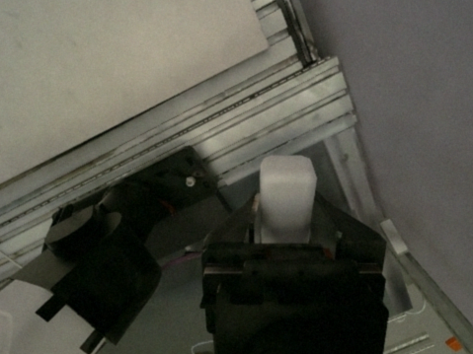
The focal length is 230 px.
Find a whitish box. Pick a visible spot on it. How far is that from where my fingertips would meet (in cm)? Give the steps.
Where the fingertips would meet: at (285, 205), depth ≈ 19.6 cm
Whitish box: at (278, 177), depth ≈ 15.6 cm
Ahead = object depth − fingertip depth = 15.6 − 19.6 = -4.0 cm
Right of the fingertips ≈ -0.7 cm
Down from the fingertips ≈ -2.7 cm
Distance = √(ahead² + right² + down²) = √((-4.0)² + (-0.7)² + (-2.7)²) = 4.9 cm
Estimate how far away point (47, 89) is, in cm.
25.0
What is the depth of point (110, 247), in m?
0.170
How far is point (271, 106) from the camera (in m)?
0.293
